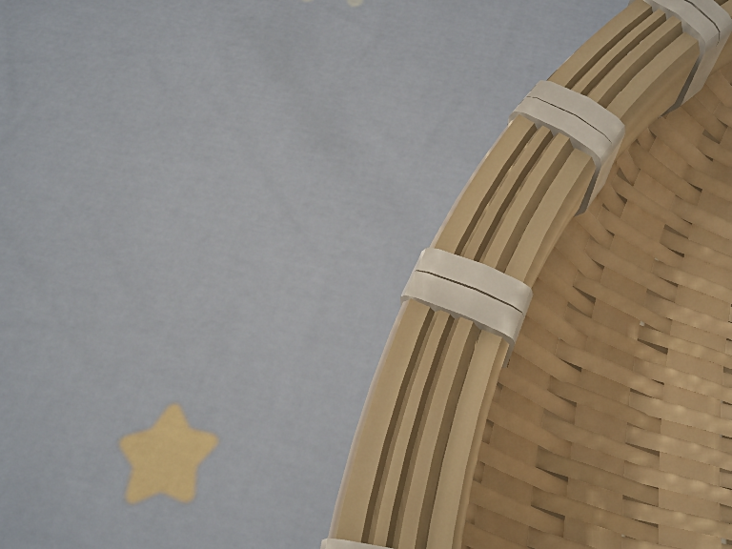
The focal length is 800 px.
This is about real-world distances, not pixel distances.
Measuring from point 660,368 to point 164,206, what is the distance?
242mm

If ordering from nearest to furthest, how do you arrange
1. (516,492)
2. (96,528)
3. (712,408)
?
(516,492)
(712,408)
(96,528)

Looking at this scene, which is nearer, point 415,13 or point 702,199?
point 702,199

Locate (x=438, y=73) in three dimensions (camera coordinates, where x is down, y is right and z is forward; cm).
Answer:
(-9.3, 3.4, 36.9)

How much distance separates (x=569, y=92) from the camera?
0.324ft

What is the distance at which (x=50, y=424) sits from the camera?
28.8cm

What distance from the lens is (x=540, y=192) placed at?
92 mm

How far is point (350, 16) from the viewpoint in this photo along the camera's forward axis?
1.278 ft

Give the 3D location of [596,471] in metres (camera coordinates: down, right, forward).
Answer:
(0.032, 0.038, 0.130)

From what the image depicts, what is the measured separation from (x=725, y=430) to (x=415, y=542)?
96 millimetres

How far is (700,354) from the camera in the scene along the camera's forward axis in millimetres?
146

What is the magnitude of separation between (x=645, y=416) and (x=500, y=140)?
0.224ft

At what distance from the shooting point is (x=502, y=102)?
0.359 metres

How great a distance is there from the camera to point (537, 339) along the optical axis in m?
0.124

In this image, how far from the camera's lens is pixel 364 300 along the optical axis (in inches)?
12.21

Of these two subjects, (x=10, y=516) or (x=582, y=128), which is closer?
(x=582, y=128)

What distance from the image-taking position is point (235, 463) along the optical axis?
0.916ft

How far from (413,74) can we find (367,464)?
0.316m

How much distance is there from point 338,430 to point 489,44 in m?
0.201

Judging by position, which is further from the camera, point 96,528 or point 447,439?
point 96,528

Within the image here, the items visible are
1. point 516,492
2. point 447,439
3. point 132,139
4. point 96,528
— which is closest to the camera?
point 447,439

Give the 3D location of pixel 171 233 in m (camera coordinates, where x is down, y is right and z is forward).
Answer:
(-0.017, -0.080, 0.329)

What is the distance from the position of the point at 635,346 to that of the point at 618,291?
0.034 feet
